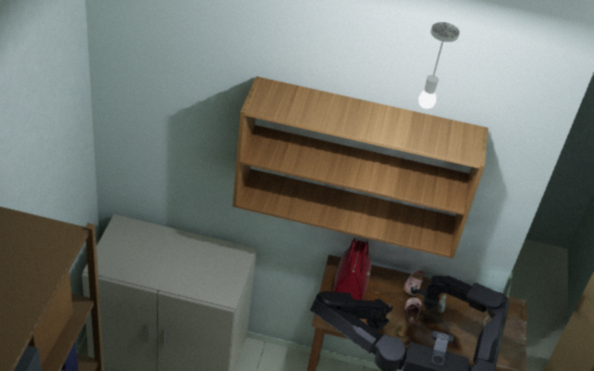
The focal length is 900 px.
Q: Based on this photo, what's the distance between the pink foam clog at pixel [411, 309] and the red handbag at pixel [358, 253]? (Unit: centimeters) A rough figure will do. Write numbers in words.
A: forty centimetres
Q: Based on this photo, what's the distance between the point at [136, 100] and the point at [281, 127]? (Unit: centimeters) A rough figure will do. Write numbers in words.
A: seventy-one centimetres
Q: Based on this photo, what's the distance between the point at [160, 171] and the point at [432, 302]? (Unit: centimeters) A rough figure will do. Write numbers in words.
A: one hundred fifty-two centimetres
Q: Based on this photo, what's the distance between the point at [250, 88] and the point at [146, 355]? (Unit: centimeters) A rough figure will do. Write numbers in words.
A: one hundred sixty-seven centimetres
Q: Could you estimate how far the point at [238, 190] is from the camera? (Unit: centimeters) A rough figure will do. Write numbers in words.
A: four hundred twenty centimetres
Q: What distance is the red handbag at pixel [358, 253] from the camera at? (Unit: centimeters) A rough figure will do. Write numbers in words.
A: four hundred thirty-six centimetres
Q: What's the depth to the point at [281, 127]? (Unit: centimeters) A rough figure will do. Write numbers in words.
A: four hundred twenty-three centimetres
